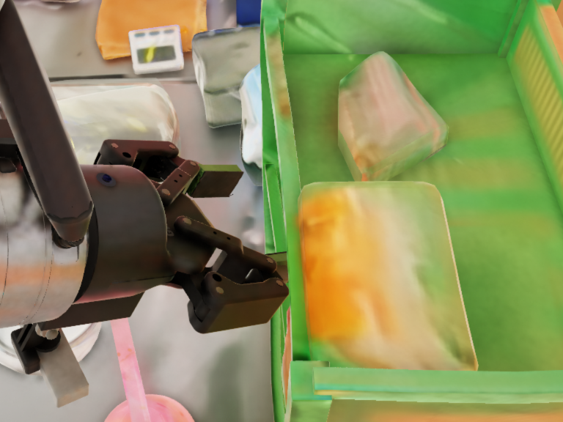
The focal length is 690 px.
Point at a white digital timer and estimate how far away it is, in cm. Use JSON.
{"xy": [161, 57], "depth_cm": 94.3}
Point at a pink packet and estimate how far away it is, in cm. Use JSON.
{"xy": [370, 146], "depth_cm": 41.6}
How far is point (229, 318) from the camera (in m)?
0.383
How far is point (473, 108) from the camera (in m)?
0.456
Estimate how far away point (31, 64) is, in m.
0.266
